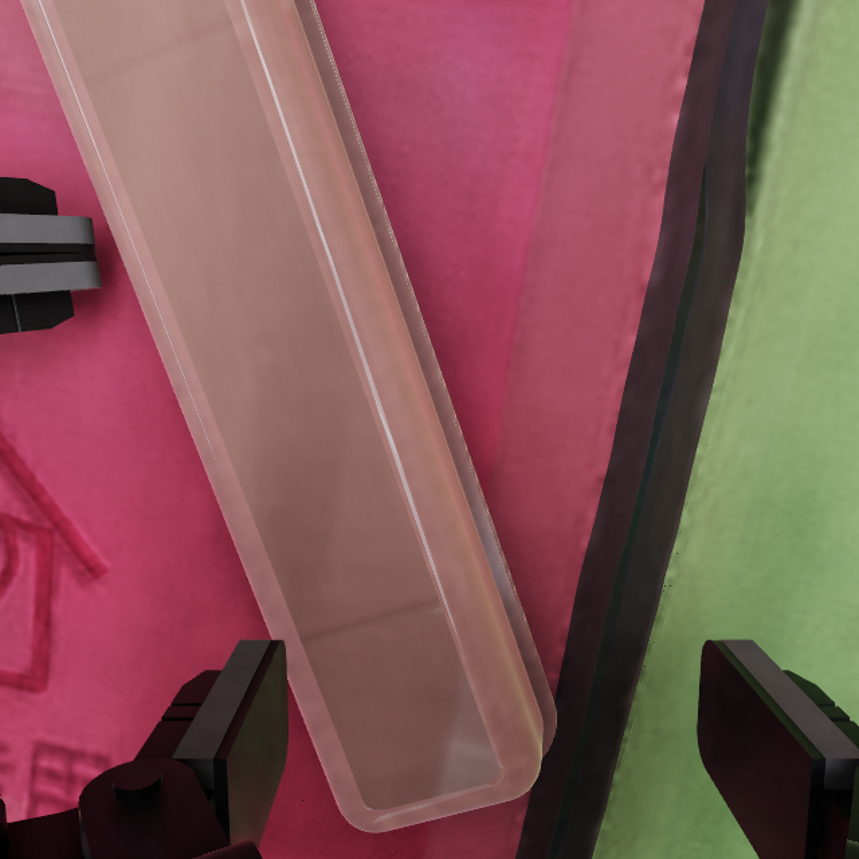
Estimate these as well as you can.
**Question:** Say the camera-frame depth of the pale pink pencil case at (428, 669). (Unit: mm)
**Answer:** 148

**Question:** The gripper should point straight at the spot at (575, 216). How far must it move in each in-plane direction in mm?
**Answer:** right: 18 and up: 81

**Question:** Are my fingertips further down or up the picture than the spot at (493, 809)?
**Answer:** up

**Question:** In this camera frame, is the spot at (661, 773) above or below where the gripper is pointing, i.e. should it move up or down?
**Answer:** down

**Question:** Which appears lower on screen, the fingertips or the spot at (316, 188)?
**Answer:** the fingertips

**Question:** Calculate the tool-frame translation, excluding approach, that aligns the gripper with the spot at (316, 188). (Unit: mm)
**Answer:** left: 30 and up: 83

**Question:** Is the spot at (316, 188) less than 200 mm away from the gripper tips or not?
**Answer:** yep

